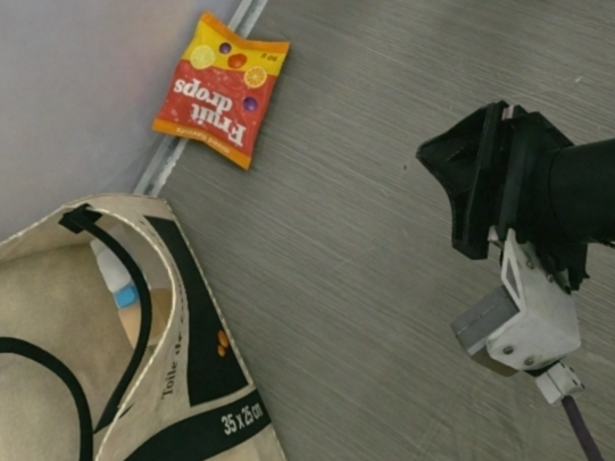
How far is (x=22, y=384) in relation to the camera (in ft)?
1.606

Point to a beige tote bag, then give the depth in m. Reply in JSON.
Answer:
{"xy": [127, 420], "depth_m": 0.439}

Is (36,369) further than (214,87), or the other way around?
(214,87)

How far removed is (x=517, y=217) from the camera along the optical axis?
12.59 inches

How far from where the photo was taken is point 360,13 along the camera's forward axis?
2.098 feet

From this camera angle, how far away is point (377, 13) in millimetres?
635

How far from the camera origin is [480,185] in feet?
1.128

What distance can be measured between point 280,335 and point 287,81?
29.7 centimetres

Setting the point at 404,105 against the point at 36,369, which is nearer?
the point at 36,369

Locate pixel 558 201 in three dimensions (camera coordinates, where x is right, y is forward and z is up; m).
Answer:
(0.138, 0.319, 0.017)

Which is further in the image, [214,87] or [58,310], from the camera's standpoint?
[214,87]

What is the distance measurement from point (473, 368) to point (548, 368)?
0.267 metres

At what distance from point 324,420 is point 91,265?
314mm

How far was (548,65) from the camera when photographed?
59.0cm

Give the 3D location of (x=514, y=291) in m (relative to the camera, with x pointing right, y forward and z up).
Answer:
(0.108, 0.303, -0.031)

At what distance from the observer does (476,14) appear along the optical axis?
24.03 inches

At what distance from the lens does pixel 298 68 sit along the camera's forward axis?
651mm

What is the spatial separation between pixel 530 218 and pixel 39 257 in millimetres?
475
